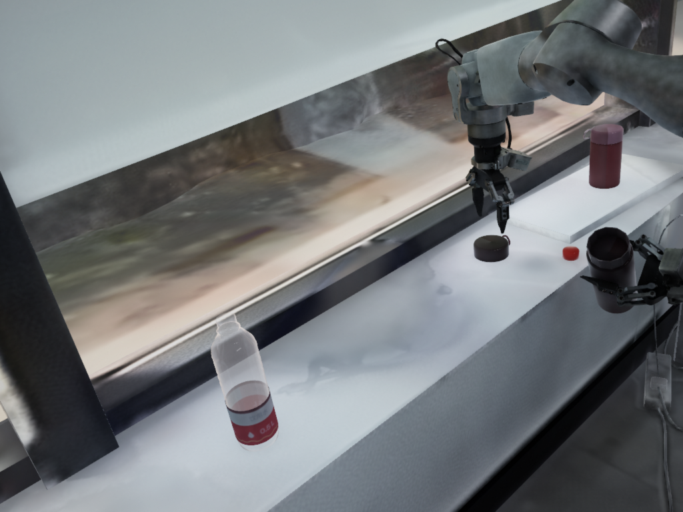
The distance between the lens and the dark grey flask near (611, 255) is 98.6 centimeters.
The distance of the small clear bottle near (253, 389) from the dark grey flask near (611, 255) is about 60.7 centimeters.
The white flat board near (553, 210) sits 135.0 centimeters from the camera.
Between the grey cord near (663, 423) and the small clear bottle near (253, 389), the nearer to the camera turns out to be the small clear bottle.
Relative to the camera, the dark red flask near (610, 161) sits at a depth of 137.1 centimeters.
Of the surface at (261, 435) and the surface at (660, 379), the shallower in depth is the surface at (261, 435).
